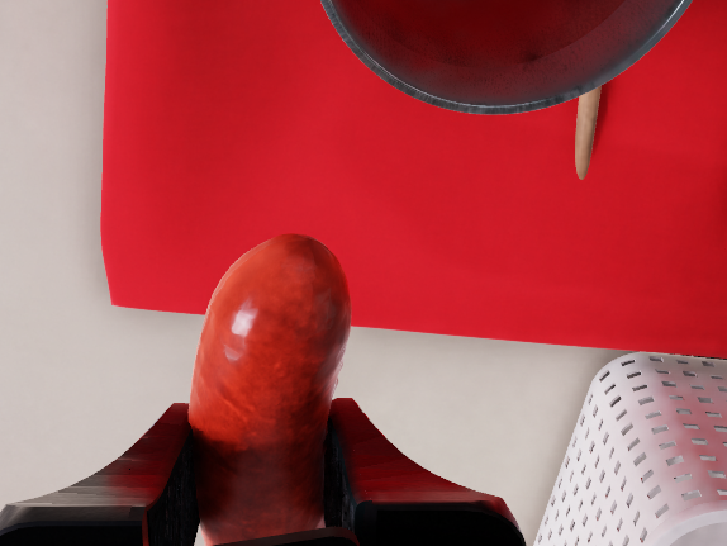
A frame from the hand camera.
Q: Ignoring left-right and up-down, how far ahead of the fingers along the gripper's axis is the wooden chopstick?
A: 93mm
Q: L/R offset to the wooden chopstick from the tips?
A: right by 90mm
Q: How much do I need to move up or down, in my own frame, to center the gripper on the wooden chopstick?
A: up by 48mm
